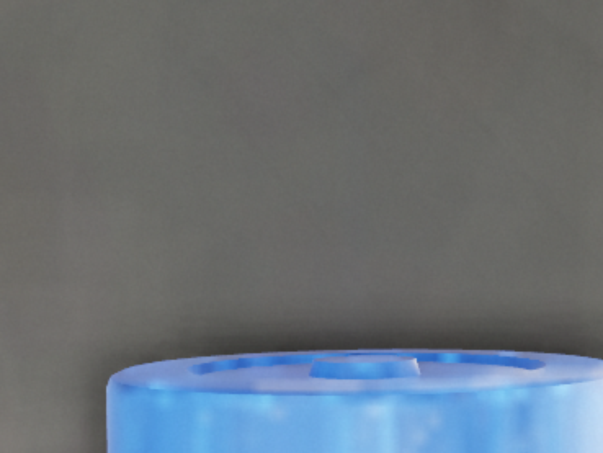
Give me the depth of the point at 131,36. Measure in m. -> approximately 0.095 m
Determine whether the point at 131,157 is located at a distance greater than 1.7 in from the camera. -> yep
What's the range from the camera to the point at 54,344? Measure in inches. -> approximately 3.7 in
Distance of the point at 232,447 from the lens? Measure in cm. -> approximately 6.2 cm
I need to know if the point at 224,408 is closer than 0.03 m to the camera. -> nope
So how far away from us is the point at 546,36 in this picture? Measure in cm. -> approximately 9.5 cm
